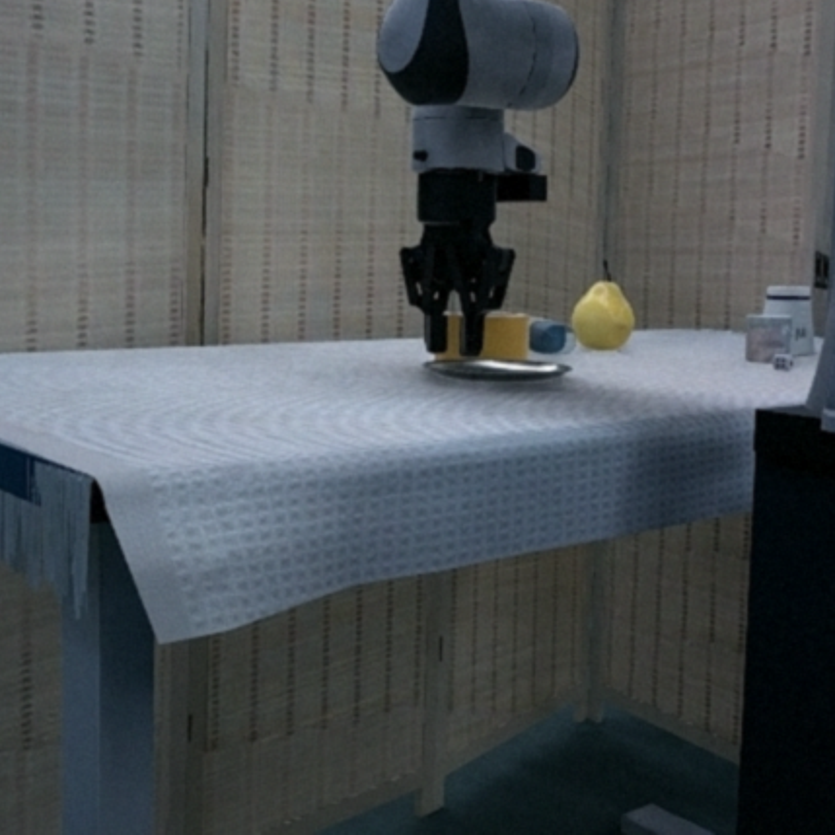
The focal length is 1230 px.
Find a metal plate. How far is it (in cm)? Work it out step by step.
Pixel: (510, 374)
Edges: (430, 370), (570, 370)
Span in the image = 570 - 430 = 140 px
Physical span ~ 12.5 cm
Distance from the camera = focal length * physical span / span in the image = 1230 * 12.5 / 140 = 109.8 cm
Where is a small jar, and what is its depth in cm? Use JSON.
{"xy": [769, 339], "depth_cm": 138.6}
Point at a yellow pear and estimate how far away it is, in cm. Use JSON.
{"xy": [598, 312], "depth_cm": 150.7}
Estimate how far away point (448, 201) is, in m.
1.135
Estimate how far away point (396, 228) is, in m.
1.815
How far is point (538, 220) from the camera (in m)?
2.111
